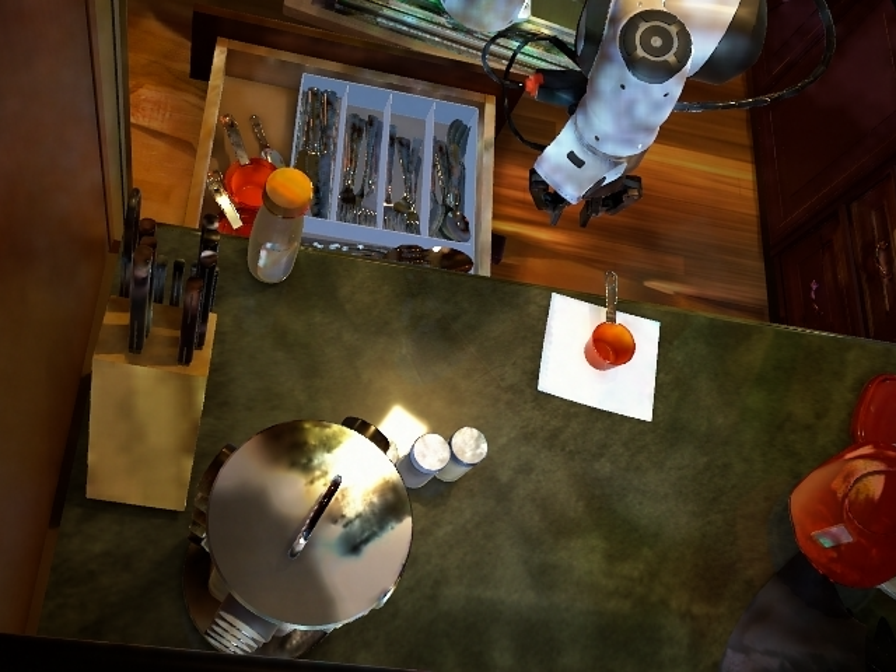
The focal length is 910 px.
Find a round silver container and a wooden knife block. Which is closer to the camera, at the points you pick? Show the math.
Round silver container: pixel (296, 482), depth ≈ 71.6 cm
Wooden knife block: pixel (139, 396), depth ≈ 86.9 cm
Depths: 71.6 < 86.9
Answer: round silver container
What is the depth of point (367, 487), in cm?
73.0
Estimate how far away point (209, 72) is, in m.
1.454
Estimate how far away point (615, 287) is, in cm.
120.5
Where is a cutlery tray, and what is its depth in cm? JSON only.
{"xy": [433, 122], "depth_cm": 142.7}
